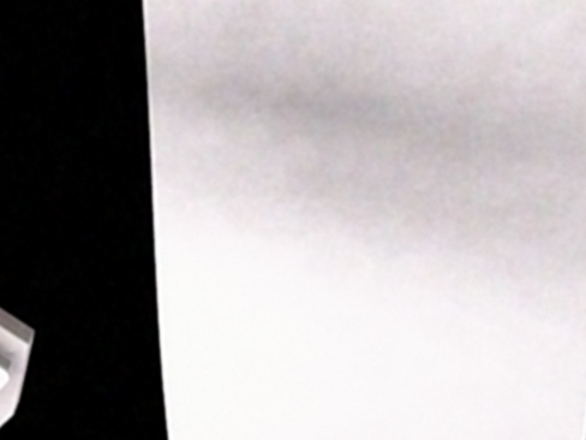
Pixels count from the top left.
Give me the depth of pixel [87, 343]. 22.4 cm
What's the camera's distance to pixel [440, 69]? 19.3 cm
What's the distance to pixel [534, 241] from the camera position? 20.6 cm
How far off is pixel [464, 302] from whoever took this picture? 21.2 cm
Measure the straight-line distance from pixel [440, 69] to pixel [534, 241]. 3.2 cm
